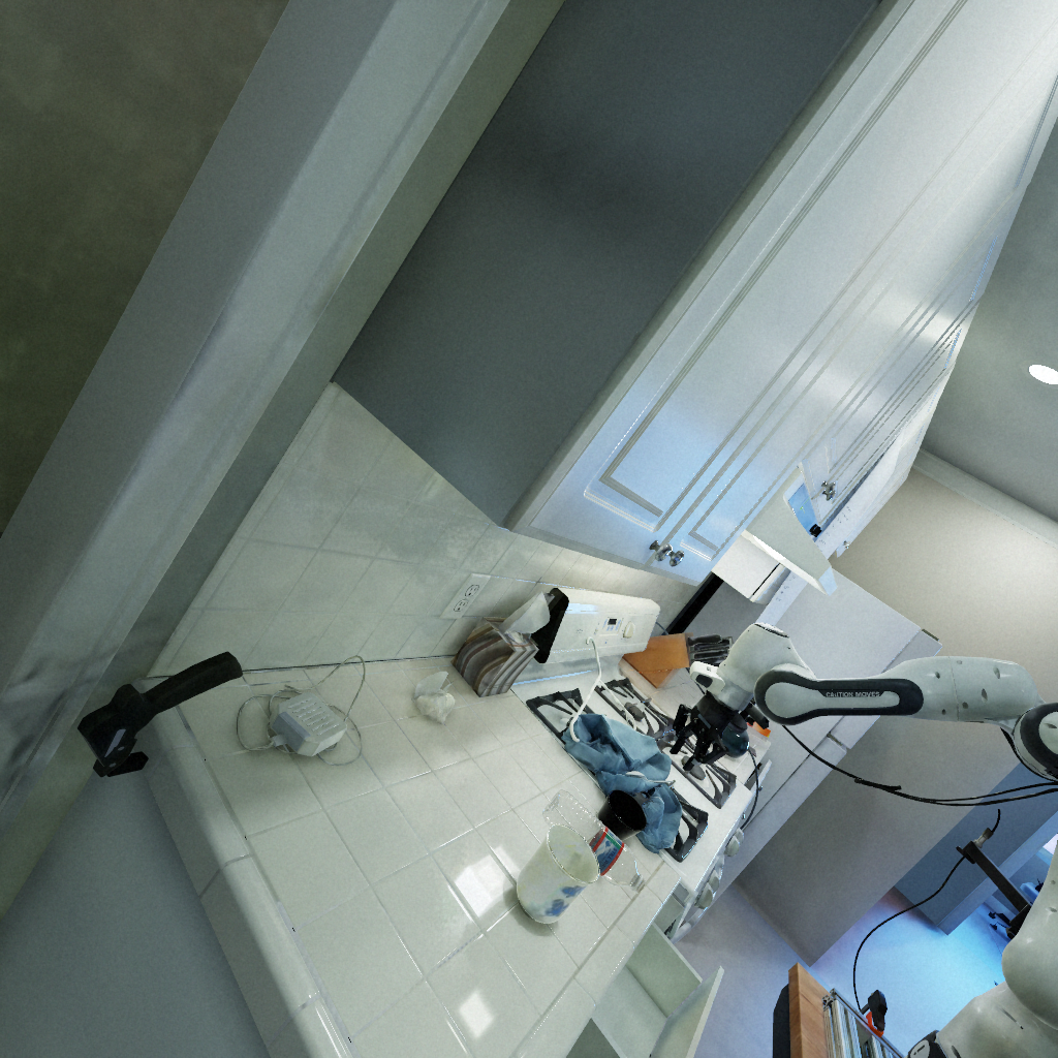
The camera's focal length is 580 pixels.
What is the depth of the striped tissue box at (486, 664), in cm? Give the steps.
Physical size ≈ 14.7 cm
Opposite edges: (470, 686), (512, 631)
Size in the image = √((512 - 470)² + (686 - 631)²) = 69 px
Depth = focal length · physical size / size in the image = 580 · 14.7 / 69 = 123.6 cm
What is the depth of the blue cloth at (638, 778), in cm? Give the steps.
Physical size ≈ 29.8 cm
Opposite edges: (585, 713), (678, 828)
Size in the image = √((678 - 585)² + (828 - 713)²) = 148 px
Depth = focal length · physical size / size in the image = 580 · 29.8 / 148 = 116.8 cm
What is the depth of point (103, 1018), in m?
0.684
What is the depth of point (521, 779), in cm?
105.6
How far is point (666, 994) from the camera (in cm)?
104.3
